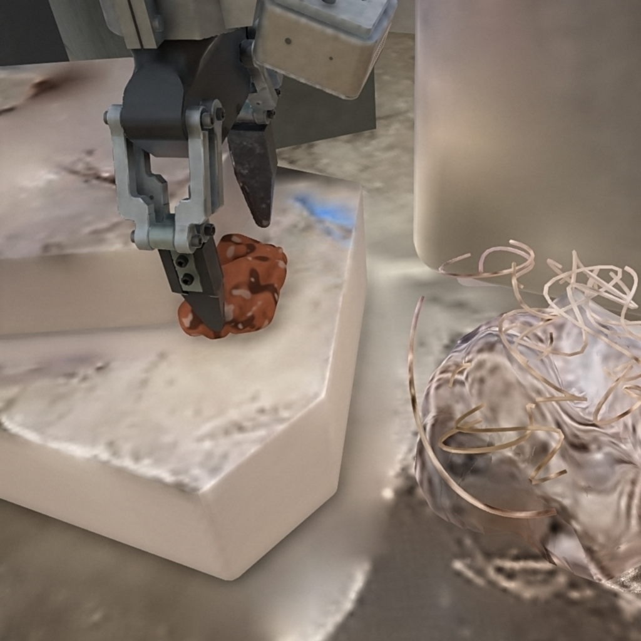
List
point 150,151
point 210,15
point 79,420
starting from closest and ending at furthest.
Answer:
point 210,15 < point 150,151 < point 79,420

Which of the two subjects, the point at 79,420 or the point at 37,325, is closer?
the point at 79,420

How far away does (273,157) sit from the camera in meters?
0.365

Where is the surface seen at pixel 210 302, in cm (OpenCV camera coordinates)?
(-4.9, -0.8, 31.7)

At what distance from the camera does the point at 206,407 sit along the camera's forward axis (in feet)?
1.065

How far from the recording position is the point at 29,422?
0.327 meters

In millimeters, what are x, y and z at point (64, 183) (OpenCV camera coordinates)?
(-134, -72, 369)

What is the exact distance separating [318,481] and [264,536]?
38 mm

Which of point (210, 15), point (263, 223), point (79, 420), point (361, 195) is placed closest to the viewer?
point (210, 15)

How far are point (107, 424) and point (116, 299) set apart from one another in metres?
0.063

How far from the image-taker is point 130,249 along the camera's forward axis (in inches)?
12.81

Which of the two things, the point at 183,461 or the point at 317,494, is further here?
the point at 317,494

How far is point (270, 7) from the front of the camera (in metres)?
0.238

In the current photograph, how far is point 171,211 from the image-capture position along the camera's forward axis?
343 millimetres

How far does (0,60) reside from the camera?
1.696ft

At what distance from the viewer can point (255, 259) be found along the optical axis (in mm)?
363

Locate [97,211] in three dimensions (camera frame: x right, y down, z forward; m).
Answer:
(-0.109, -0.053, 0.348)

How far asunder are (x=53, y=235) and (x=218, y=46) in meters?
0.124

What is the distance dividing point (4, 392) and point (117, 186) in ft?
0.440

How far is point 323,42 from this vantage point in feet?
0.791

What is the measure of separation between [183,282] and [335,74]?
107 millimetres

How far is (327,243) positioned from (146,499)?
0.560 feet
